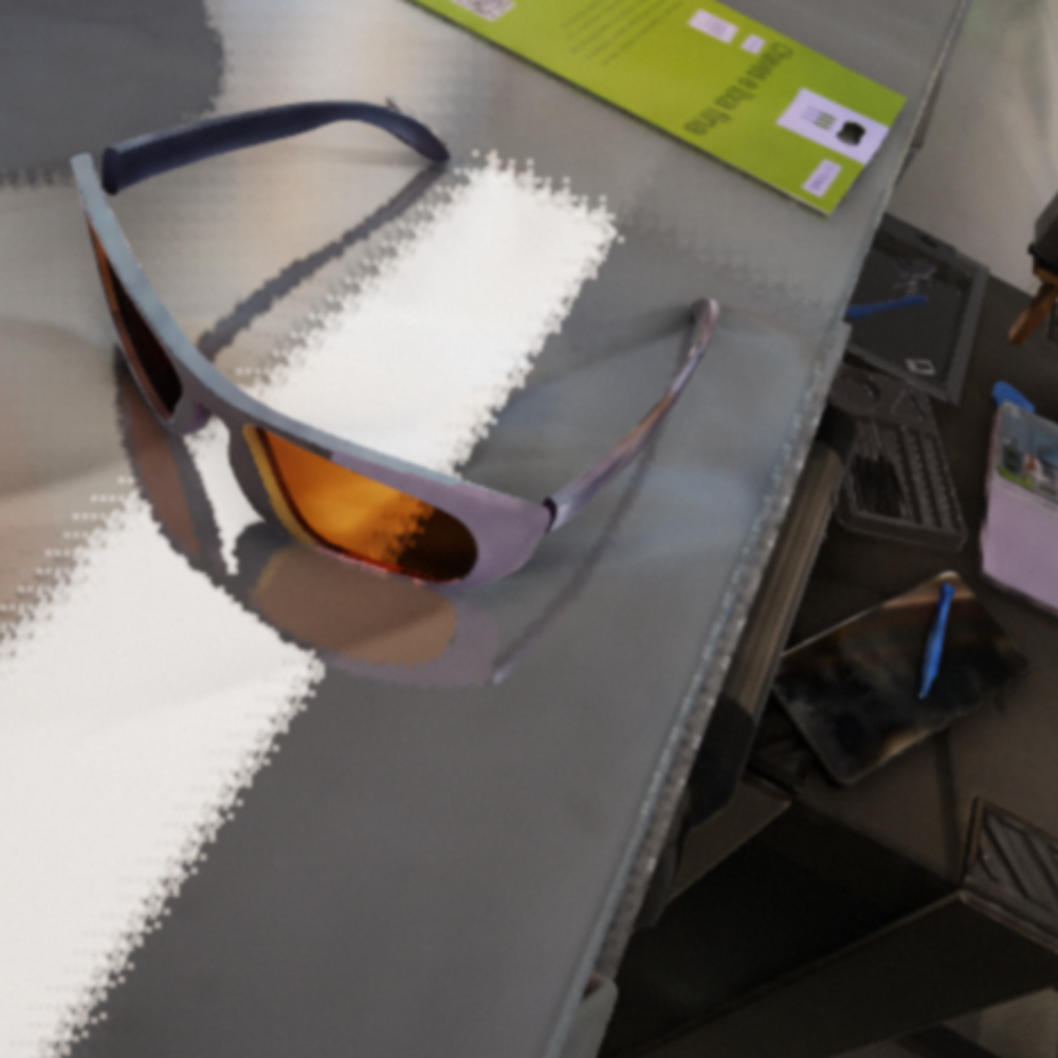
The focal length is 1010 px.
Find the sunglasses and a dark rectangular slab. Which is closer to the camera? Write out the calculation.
Sunglasses: at (477, 527), depth: about 21.5 cm
Dark rectangular slab: at (850, 727), depth: about 52.5 cm
Comparison: 21.5 < 52.5
Answer: sunglasses
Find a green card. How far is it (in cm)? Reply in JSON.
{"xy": [725, 105], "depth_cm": 39.8}
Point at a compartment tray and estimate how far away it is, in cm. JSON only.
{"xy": [936, 530], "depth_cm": 62.5}
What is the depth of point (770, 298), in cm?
33.8
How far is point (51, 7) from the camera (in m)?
0.337
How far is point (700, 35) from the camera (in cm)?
42.8
